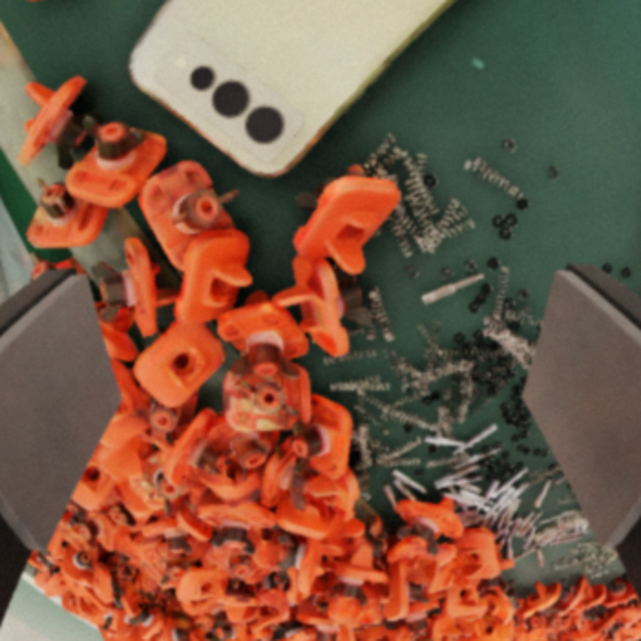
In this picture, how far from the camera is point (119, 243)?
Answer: around 16.0 cm
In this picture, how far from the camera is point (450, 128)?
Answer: around 13.1 cm
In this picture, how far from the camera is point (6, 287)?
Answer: around 17.4 cm
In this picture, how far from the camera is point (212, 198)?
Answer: around 13.0 cm
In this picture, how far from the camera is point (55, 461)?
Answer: around 5.1 cm
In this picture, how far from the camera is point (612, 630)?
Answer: around 24.3 cm
